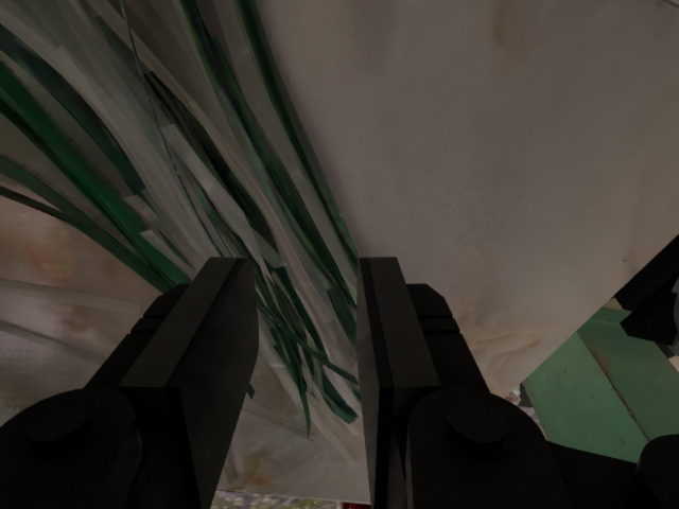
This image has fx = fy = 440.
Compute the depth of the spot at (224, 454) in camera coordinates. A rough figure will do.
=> Roughly 6 cm.
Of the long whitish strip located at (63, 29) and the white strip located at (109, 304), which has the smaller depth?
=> Going with the long whitish strip.
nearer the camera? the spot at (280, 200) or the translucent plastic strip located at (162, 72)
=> That would be the translucent plastic strip located at (162, 72).
